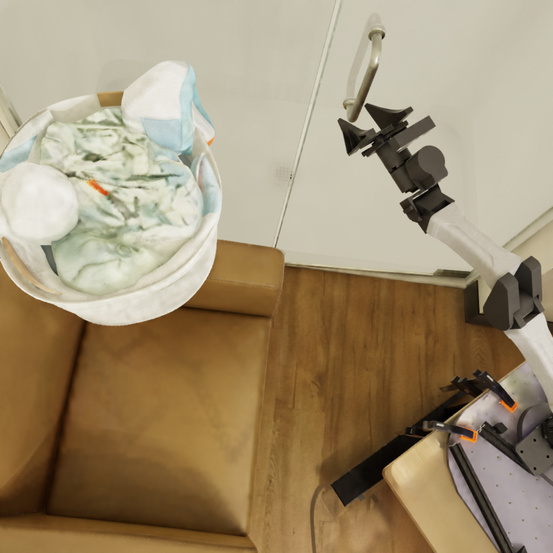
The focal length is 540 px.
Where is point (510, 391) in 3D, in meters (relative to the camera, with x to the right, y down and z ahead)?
(0.514, 0.253, 1.189)

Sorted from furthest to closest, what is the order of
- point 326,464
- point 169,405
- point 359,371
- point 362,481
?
1. point 359,371
2. point 326,464
3. point 362,481
4. point 169,405

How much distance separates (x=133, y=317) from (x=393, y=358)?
1153 mm

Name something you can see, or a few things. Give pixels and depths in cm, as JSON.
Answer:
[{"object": "white laundry basket", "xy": [121, 314], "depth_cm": 107.4}, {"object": "green patterned cloth", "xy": [141, 191], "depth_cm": 95.8}]

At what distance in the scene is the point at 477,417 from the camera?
1163 millimetres

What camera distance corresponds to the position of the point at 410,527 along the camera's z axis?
181.4 centimetres

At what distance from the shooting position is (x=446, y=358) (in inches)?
80.05

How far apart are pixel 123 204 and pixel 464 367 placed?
1525 millimetres

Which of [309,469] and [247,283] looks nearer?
[247,283]

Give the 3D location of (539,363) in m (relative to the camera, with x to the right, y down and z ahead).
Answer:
(0.497, 0.164, 1.023)

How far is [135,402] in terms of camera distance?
4.533 ft

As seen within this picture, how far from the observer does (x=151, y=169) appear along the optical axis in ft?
3.231

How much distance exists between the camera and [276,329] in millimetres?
1995

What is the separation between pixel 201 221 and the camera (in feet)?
3.187

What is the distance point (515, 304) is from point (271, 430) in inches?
43.40

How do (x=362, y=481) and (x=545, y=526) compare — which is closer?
(x=545, y=526)

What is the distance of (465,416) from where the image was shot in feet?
3.810

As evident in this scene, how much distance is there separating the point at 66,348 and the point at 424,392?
125.5 cm
